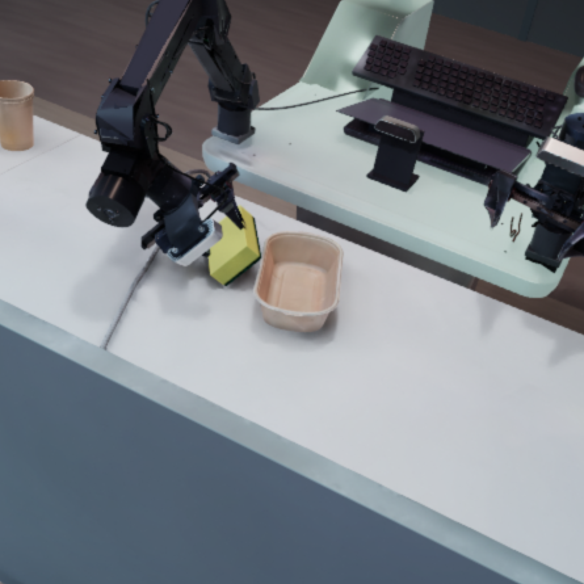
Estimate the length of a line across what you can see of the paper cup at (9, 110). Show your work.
Physical size ≈ 11.5 cm
Opposite edges: (9, 80), (9, 150)
Size in the image = 150 - 80 = 70 px
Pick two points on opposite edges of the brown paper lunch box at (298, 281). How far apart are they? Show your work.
Physical size ≈ 11.2 cm
Opposite edges: (257, 275), (339, 287)
Size in the image = √((339 - 257)² + (287 - 275)²) = 83 px
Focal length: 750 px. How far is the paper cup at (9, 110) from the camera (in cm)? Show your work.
Depth = focal length × physical size / size in the image = 750 × 11.5 / 70 = 123.2 cm
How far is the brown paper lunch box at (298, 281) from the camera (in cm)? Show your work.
Depth = focal length × physical size / size in the image = 750 × 11.2 / 83 = 101.2 cm
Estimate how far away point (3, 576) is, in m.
0.650
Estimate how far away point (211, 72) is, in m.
1.217
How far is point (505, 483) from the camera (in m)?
0.858
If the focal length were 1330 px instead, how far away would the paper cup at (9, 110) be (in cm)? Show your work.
Depth = focal length × physical size / size in the image = 1330 × 11.5 / 70 = 218.5 cm
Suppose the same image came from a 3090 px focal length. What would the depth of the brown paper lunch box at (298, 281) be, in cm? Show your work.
Depth = focal length × physical size / size in the image = 3090 × 11.2 / 83 = 417.0 cm
